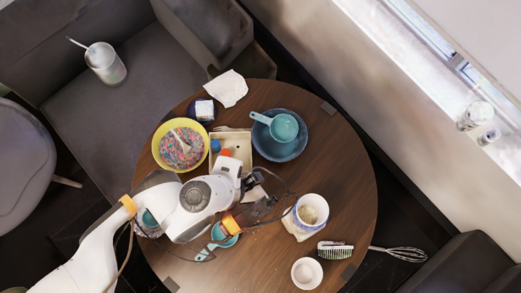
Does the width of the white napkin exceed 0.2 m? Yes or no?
No.
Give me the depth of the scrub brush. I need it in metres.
1.40
